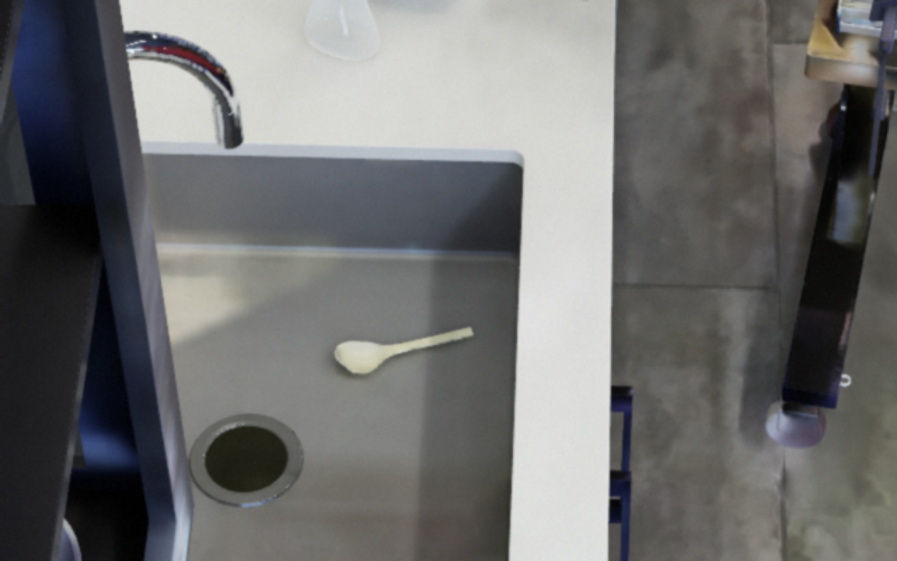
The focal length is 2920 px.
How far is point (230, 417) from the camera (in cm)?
291.2
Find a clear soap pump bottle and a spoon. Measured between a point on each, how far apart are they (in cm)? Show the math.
Clear soap pump bottle: at (345, 41), depth: about 298.0 cm
Spoon: at (369, 356), depth: about 296.0 cm
Offset across the image: about 32.2 cm
Depth offset = 298.0 - 296.0 = 2.0 cm
Straight-line distance = sqrt(offset across the image^2 + depth offset^2) = sqrt(32.2^2 + 2.0^2) = 32.3 cm
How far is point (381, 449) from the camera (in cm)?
288.9
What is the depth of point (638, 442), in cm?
375.6
